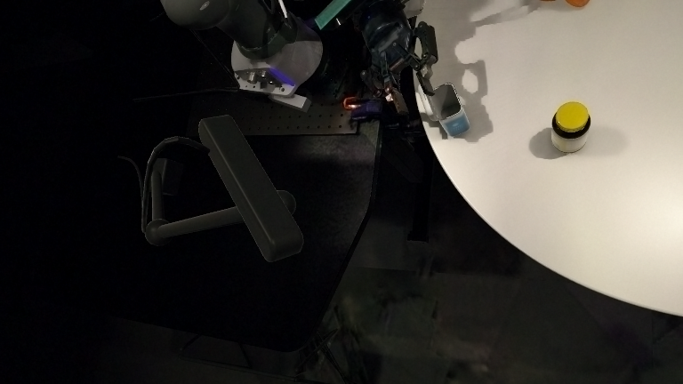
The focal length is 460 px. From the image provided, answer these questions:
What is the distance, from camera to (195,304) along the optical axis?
102.9 centimetres

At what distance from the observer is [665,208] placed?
65.8 cm

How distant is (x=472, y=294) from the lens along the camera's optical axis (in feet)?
5.63

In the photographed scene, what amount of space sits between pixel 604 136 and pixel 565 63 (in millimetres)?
137

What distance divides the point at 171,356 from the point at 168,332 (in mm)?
108

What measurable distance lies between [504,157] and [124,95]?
1042mm

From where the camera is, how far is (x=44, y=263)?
1257mm

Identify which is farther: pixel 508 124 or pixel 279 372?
pixel 279 372

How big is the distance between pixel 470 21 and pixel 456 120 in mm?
220

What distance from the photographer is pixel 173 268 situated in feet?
3.54

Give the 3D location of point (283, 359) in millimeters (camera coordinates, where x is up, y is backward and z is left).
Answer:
(-692, -1917, 240)

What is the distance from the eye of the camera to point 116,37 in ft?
4.50

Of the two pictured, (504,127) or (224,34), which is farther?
(224,34)

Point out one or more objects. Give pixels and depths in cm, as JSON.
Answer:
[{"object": "small container", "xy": [440, 109], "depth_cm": 80.6}]

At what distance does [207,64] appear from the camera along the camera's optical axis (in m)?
1.18

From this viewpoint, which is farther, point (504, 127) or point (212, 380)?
point (212, 380)

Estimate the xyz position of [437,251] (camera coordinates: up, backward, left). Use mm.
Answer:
(-230, -1805, -375)

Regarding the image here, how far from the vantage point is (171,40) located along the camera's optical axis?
127.2 centimetres
